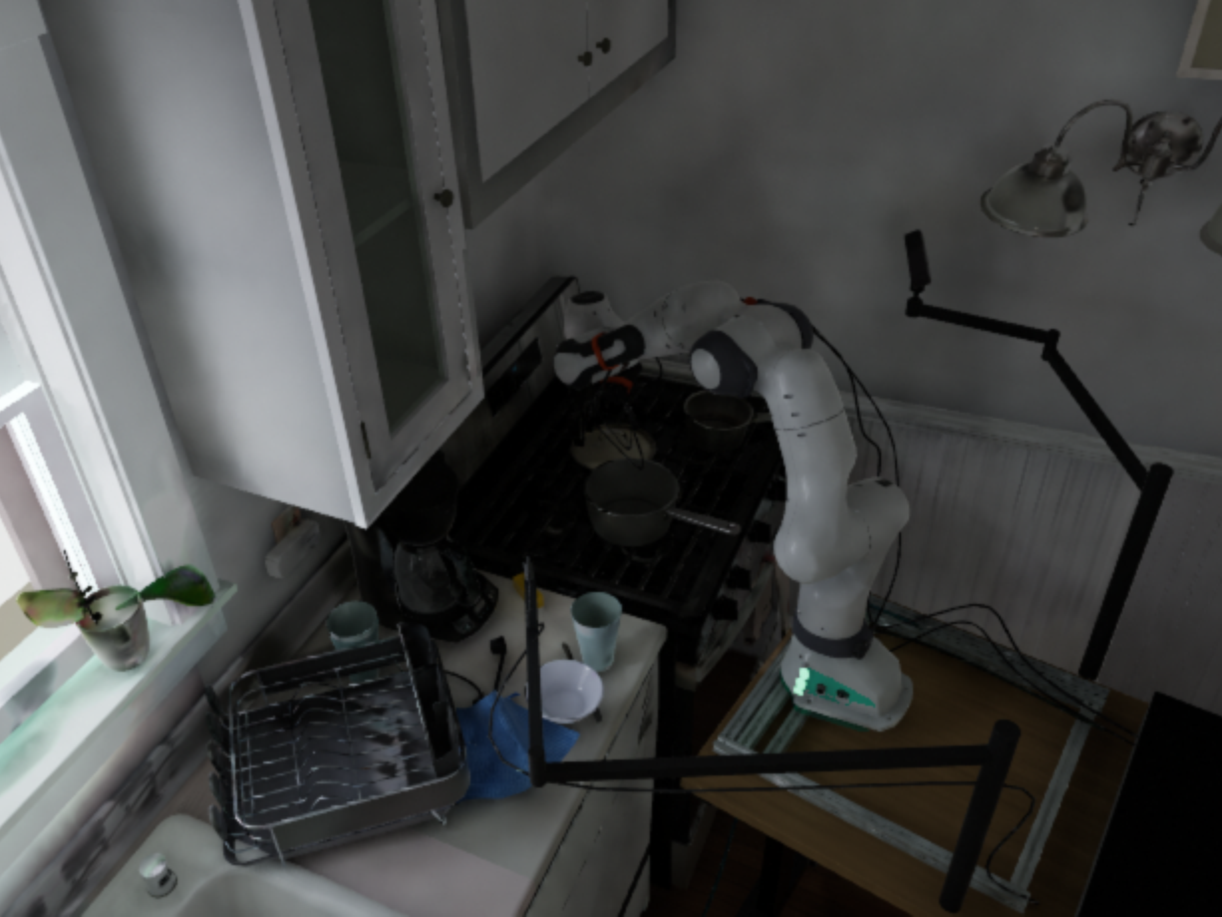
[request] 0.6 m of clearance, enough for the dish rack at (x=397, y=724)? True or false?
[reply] true
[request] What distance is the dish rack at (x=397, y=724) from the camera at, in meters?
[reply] 1.8
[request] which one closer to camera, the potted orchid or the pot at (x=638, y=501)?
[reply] potted orchid
